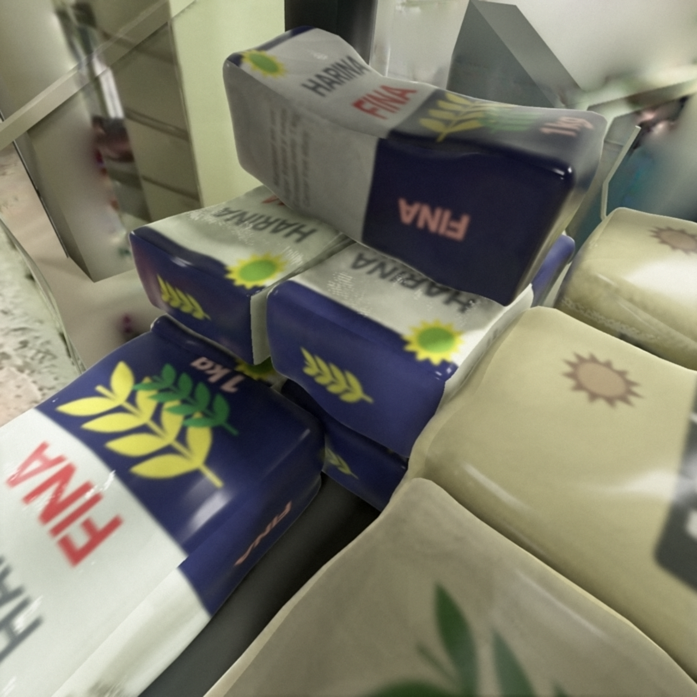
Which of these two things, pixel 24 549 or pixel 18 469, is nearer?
pixel 24 549

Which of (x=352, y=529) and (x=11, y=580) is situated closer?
(x=11, y=580)

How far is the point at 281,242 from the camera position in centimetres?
20.0

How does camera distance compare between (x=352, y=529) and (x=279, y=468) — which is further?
(x=352, y=529)

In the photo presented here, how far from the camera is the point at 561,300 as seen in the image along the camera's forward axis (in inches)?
8.22

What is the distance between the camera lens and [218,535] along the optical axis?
0.528 ft

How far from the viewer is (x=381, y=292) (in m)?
0.177

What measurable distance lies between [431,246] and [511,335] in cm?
5.1

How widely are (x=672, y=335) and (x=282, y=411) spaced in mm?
189

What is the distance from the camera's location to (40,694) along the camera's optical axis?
0.409 feet

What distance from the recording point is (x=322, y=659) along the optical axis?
0.071 m

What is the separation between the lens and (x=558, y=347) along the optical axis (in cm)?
15.5

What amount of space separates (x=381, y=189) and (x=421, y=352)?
78 mm

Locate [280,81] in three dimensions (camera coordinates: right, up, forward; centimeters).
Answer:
(-3.3, 13.1, 18.9)

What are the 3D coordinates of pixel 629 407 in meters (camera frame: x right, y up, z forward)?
(0.097, -0.020, 0.134)

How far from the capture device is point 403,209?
17.0 centimetres

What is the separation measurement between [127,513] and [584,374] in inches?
7.49
